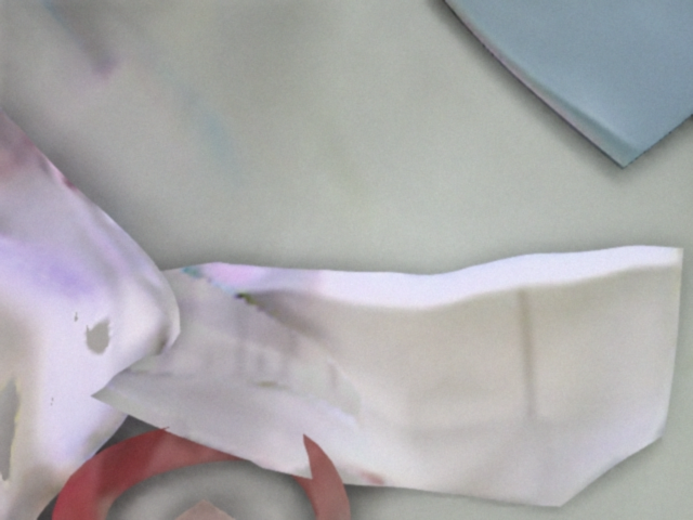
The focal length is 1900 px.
The direct distance between point (x=119, y=216) and the folded white offcut @ (x=491, y=360) works out to 0.086 m.
The range from the camera to point (x=444, y=391) is 0.400 m.
The estimated depth of the folded white offcut @ (x=491, y=360) from the camera is 0.399 m.
